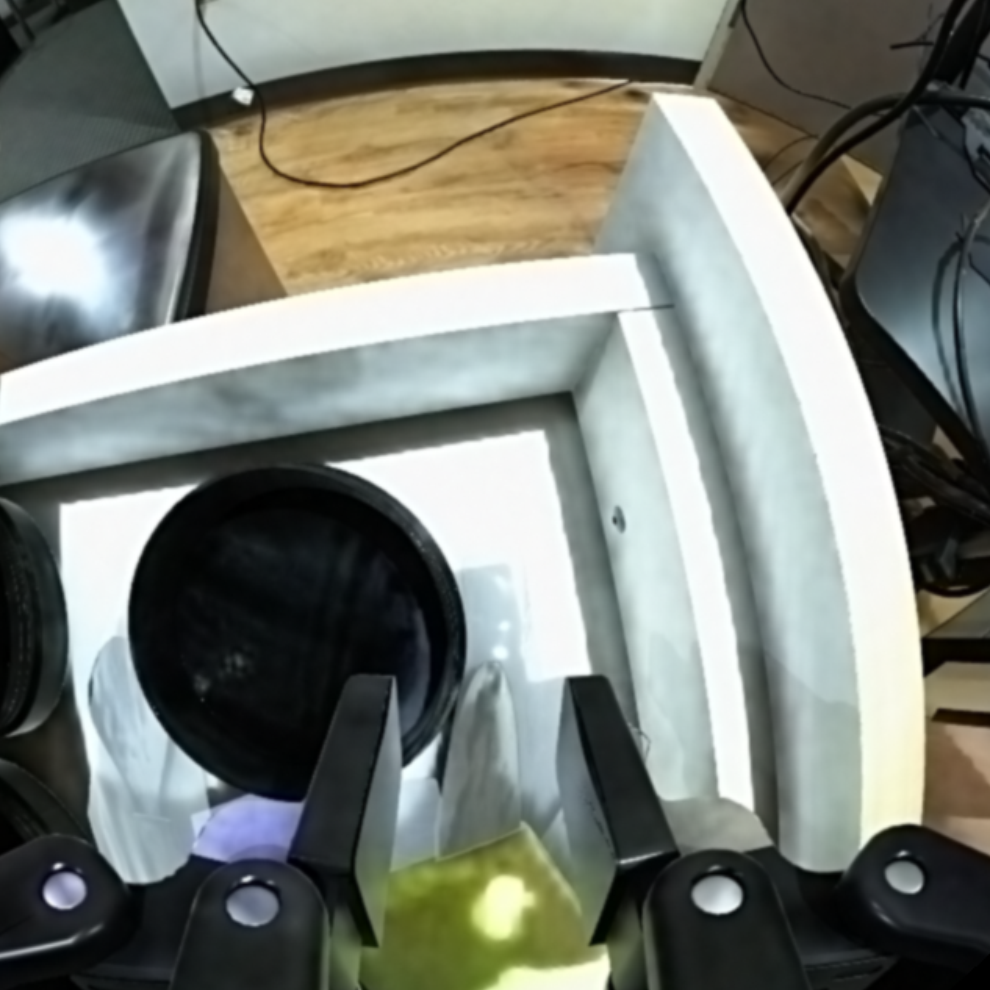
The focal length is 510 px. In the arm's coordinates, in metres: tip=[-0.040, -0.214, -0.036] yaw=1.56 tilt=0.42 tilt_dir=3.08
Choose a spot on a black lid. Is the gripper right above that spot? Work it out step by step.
Black lid: at (8, 577)
Going straight down, the gripper lands at: (471, 667)
Offset right in the picture: about -0.151 m
Offset up in the picture: about 0.009 m
Picture right, in the arm's axes = (cos(yaw), sin(yaw)) = (cos(1.56), sin(1.56)) = (0.011, 1.000)
Picture up, in the arm's axes = (-sin(yaw), cos(yaw)) = (-1.000, 0.011)
Move = offset right * picture right + offset up * picture up = -0.151 * (0.011, 1.000) + 0.009 * (-1.000, 0.011) = (-0.011, -0.151) m
New position = tip + move = (-0.040, -0.214) + (-0.011, -0.151) = (-0.051, -0.365) m
Distance to move = sqrt((-0.011)^2 + (-0.151)^2) = 0.151 m
Lined up (within 0.02 m)? 0.151 >= 0.02, so no
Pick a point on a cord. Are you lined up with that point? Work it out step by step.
Cord: at (982, 210)
Going straight down, the gripper lands at: (471, 667)
Offset right in the picture: about 0.273 m
Offset up in the picture: about 0.182 m
Picture right, in the arm's axes = (cos(yaw), sin(yaw)) = (cos(1.56), sin(1.56)) = (0.011, 1.000)
Picture up, in the arm's axes = (-sin(yaw), cos(yaw)) = (-1.000, 0.011)
Move = offset right * picture right + offset up * picture up = 0.273 * (0.011, 1.000) + 0.182 * (-1.000, 0.011) = (-0.179, 0.275) m
New position = tip + move = (-0.040, -0.214) + (-0.179, 0.275) = (-0.219, 0.061) m
Distance to move = sqrt((-0.179)^2 + 0.275^2) = 0.328 m
Lined up (within 0.02 m)? 0.328 >= 0.02, so no
